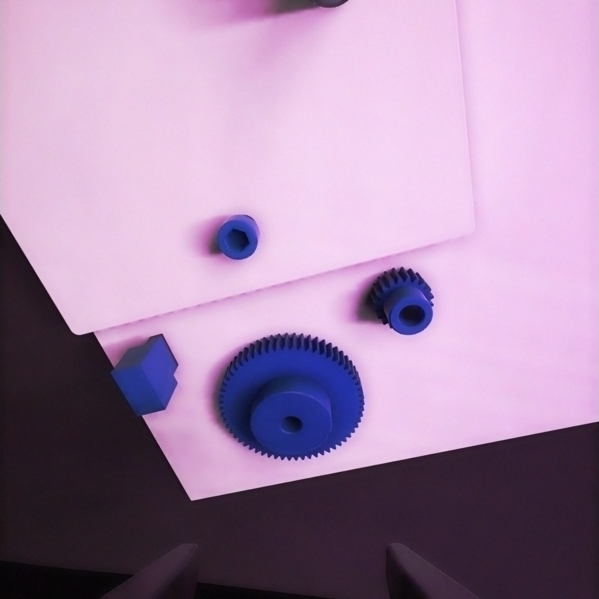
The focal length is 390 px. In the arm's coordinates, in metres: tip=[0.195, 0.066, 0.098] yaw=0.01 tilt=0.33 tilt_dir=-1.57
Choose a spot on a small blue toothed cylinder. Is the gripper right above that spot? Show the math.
Small blue toothed cylinder: at (392, 294)
Where the gripper would land: (295, 412)
Offset right in the image ≈ 0.035 m
Offset up in the image ≈ 0.049 m
Image right, in the arm's axes = (cos(yaw), sin(yaw)) = (cos(0.01), sin(0.01)) = (1.000, 0.010)
Image up, in the arm's axes = (-sin(yaw), cos(yaw)) = (-0.010, 1.000)
Move = offset right * image right + offset up * image up = 0.035 * (1.000, 0.010) + 0.049 * (-0.010, 1.000) = (0.035, 0.049) m
New position = tip + move = (0.195, 0.066) + (0.035, 0.049) = (0.230, 0.115) m
Length of the move = sqrt(0.035^2 + 0.049^2) = 0.060 m
Lined up (within 0.02 m)? 0.060 >= 0.02, so no
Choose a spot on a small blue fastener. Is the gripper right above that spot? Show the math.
Small blue fastener: at (241, 244)
Where the gripper would land: (295, 412)
Offset right in the image ≈ -0.016 m
Offset up in the image ≈ 0.070 m
Image right, in the arm's axes = (cos(yaw), sin(yaw)) = (cos(0.01), sin(0.01)) = (1.000, 0.010)
Image up, in the arm's axes = (-sin(yaw), cos(yaw)) = (-0.010, 1.000)
Move = offset right * image right + offset up * image up = -0.016 * (1.000, 0.010) + 0.070 * (-0.010, 1.000) = (-0.017, 0.070) m
New position = tip + move = (0.195, 0.066) + (-0.017, 0.070) = (0.178, 0.136) m
Length of the move = sqrt((-0.017)^2 + 0.070^2) = 0.072 m
Lined up (within 0.02 m)? 0.072 >= 0.02, so no
